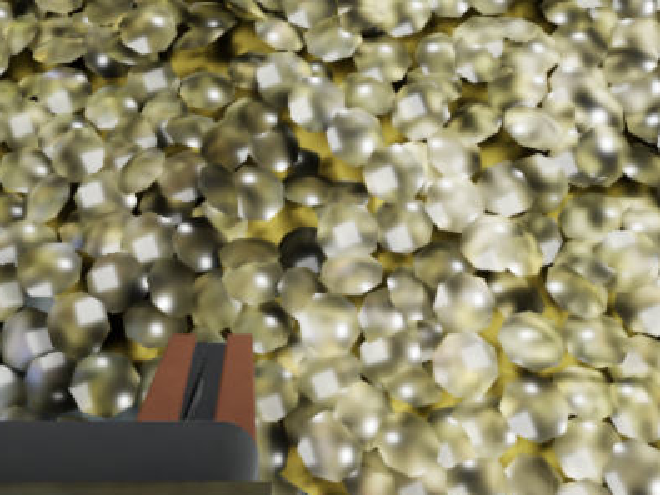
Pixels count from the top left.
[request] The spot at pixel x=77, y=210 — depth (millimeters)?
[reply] 159mm
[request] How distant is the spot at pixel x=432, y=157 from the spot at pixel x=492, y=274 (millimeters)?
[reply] 27mm
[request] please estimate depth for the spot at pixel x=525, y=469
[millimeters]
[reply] 138mm
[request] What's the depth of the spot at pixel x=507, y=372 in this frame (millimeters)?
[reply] 148mm
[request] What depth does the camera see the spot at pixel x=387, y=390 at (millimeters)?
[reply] 142mm
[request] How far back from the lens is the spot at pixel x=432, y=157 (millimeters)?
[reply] 153mm
